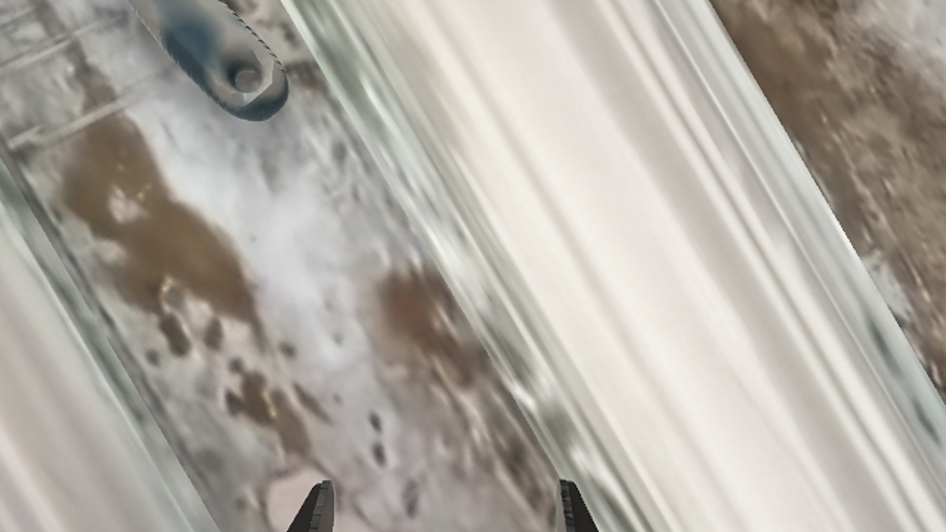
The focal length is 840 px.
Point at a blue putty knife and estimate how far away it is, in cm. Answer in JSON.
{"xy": [216, 40], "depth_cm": 27.0}
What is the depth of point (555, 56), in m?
0.26
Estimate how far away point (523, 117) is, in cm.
26.5
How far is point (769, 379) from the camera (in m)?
0.27
